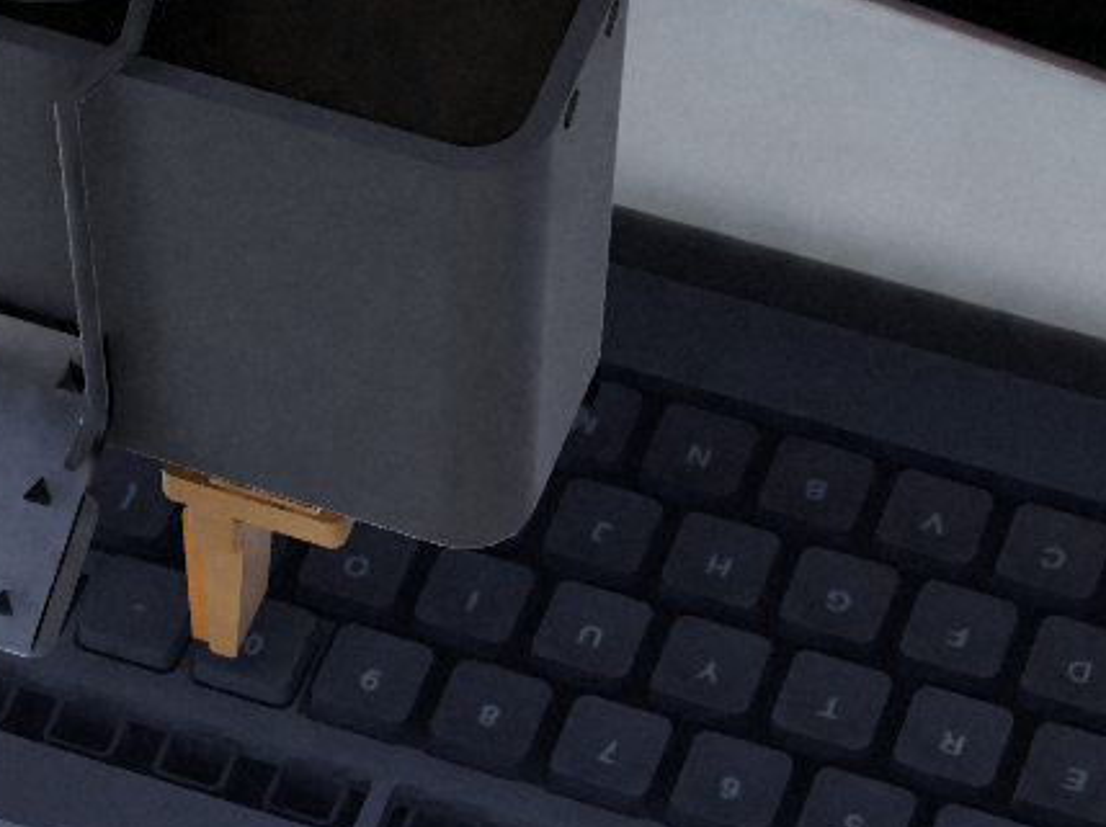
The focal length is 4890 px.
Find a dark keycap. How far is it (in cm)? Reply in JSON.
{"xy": [153, 606], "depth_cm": 75.3}
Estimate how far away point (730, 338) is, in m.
0.78
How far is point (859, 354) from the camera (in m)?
0.78
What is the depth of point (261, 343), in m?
0.64
